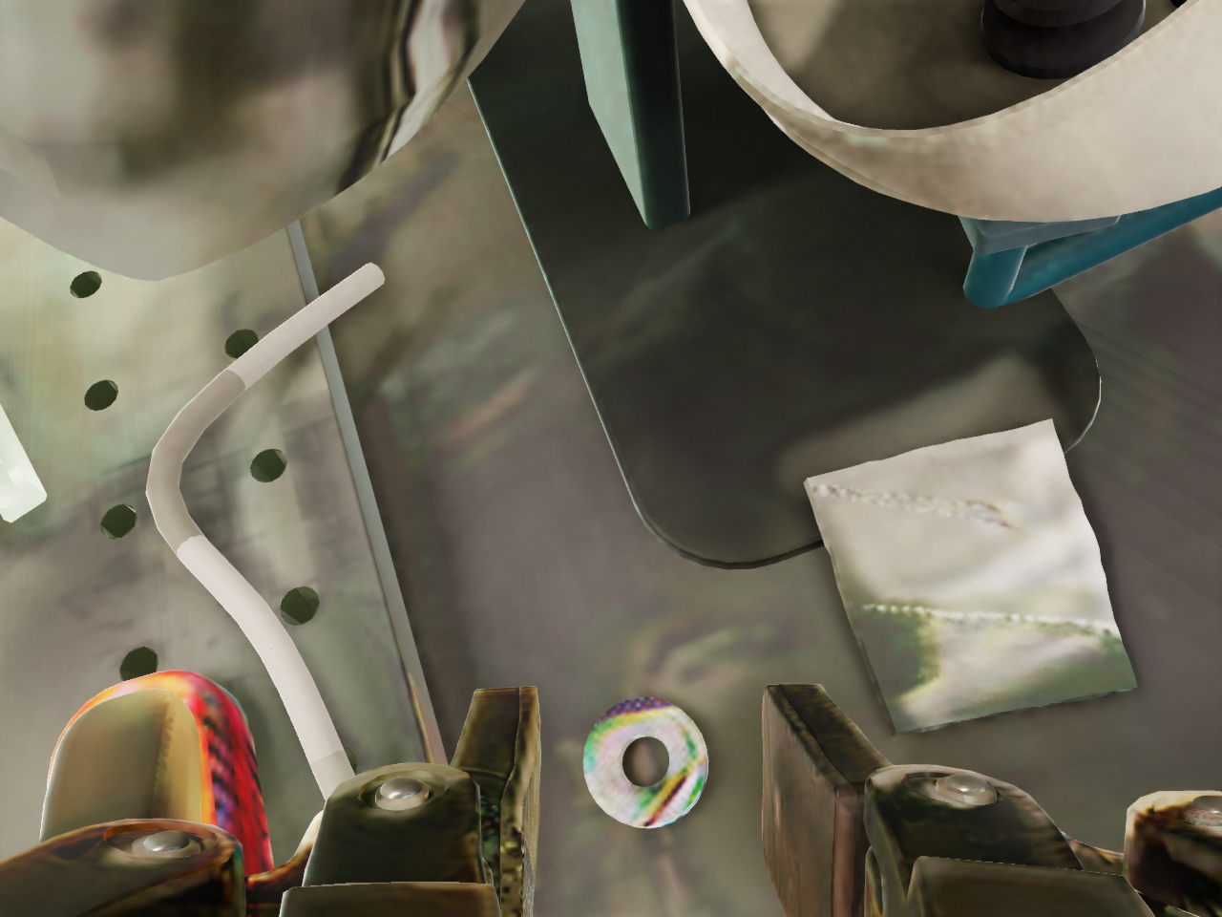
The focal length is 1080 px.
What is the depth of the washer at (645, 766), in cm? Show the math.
True span ≈ 1.9 cm
Endpoints: (645, 697), (645, 828)
Apparent span = 828 − 697 = 131 px
Depth = focal length × true span ÷ apparent span = 1080 × 1.9 ÷ 131 = 15.7 cm
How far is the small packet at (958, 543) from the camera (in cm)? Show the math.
True span ≈ 4.3 cm
Endpoints: (932, 446), (1006, 714)
Apparent span = √((1006 − 932)² + (714 − 446)²) = 278 px
Depth = focal length × true span ÷ apparent span = 1080 × 4.3 ÷ 278 = 16.7 cm
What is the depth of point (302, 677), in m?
0.14
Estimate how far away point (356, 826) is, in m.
0.08
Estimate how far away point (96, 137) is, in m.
0.06
